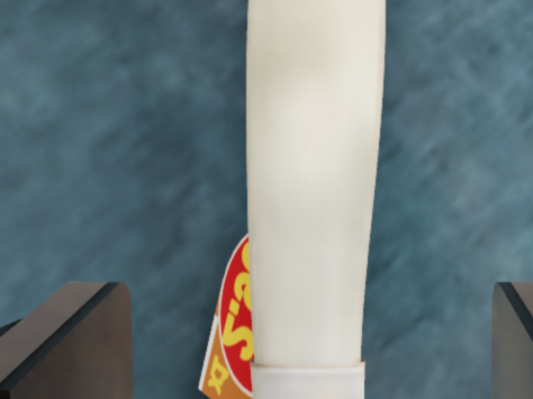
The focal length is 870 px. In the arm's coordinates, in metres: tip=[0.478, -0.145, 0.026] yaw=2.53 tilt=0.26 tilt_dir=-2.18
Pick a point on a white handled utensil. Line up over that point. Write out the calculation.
White handled utensil: pixel (278, 338)
Going straight down, the gripper lands at: (318, 350)
Gap right in the picture ≈ -0.006 m
Gap up in the picture ≈ 0.002 m
Picture right, in the arm's axes = (cos(yaw), sin(yaw)) = (cos(2.53), sin(2.53)) = (-0.819, 0.574)
Picture up, in the arm's axes = (-sin(yaw), cos(yaw)) = (-0.574, -0.819)
Move = gap right · picture right + gap up · picture up = -0.006 · (-0.819, 0.574) + 0.002 · (-0.574, -0.819) = (0.004, -0.005) m
Goal = tip + move = (0.478, -0.145) + (0.004, -0.005) = (0.482, -0.150) m
Length of the move = √(0.004² + (-0.005)²) = 0.006 m
Lined up before the move (within 0.02 m)? 0.006 < 0.02, so yes
